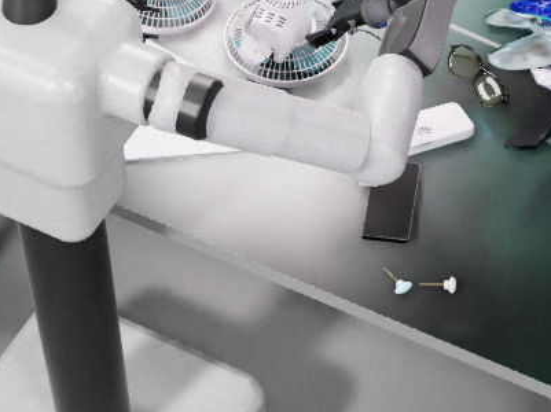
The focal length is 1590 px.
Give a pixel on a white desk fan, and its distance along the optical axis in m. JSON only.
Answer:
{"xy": [280, 19], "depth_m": 2.591}

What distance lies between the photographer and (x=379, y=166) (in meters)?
2.122

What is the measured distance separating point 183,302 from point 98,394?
0.684m

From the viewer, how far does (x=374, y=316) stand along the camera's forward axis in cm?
237.6

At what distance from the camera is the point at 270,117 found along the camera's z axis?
2.033 meters

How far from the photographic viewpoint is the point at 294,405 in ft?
10.279

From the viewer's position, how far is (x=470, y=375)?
3175 mm

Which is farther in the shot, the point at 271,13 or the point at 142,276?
the point at 142,276

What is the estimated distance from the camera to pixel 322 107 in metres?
2.087

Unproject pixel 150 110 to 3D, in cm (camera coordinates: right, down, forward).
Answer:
(-15.8, -12.0, 199.9)

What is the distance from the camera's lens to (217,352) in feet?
10.541

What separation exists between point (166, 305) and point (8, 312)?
326 mm

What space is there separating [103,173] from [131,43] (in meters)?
0.257

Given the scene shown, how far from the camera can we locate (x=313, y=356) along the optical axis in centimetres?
320.6

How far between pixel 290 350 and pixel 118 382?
2.091ft

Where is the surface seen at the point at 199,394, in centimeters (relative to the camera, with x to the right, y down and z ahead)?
(-13.5, 33.7, 285.3)

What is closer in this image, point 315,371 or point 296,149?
point 296,149

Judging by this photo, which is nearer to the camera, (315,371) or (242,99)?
(242,99)
